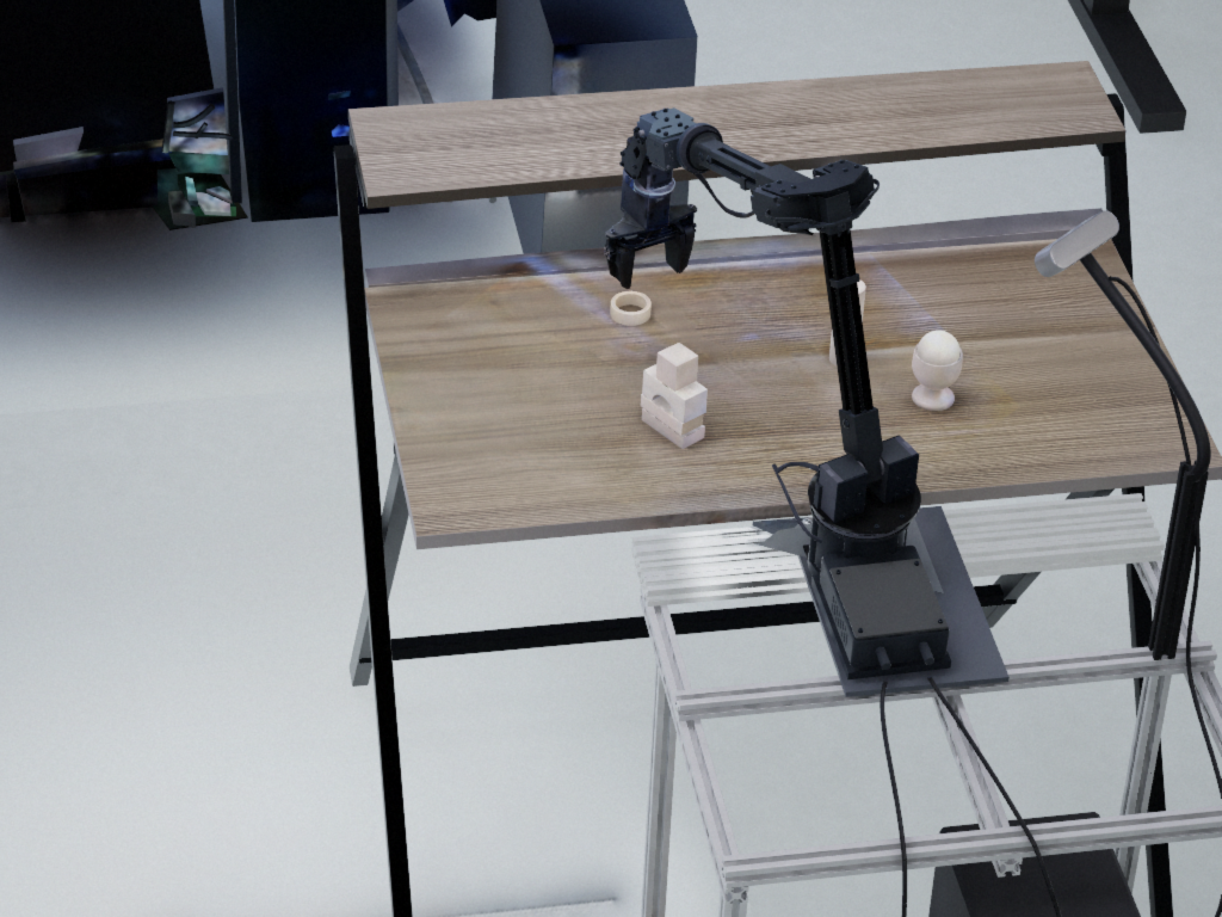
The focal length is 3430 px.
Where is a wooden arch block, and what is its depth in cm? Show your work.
Pixel: (687, 404)
Endpoints: (645, 370), (704, 413)
Size in the image = √((704 − 645)² + (413 − 370)²) = 73 px
Actual size ≈ 7.1 cm
Depth = focal length × actual size / size in the image = 3430 × 7.1 / 73 = 333.6 cm
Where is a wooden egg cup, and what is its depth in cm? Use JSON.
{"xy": [942, 377], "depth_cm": 338.0}
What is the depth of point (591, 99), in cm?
359.3
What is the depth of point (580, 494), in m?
3.288
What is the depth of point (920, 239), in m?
3.632
